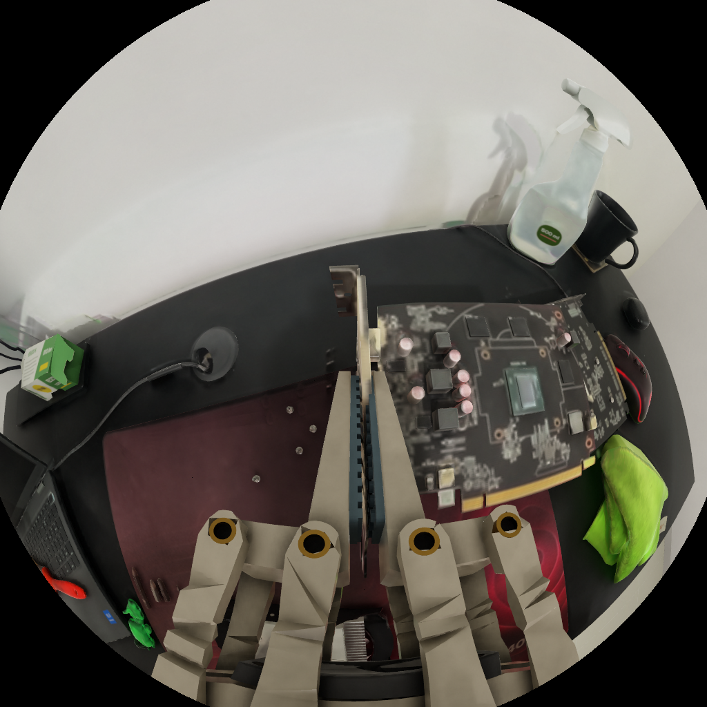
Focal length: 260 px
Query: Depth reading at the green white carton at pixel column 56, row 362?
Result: Around 17.3 centimetres
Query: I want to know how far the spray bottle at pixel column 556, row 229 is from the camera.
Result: Around 22.4 centimetres
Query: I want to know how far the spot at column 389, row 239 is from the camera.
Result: Around 29.3 centimetres
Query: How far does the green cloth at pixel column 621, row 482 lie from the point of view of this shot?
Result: Around 14.1 centimetres
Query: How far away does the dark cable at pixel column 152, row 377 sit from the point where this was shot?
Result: Around 21.1 centimetres
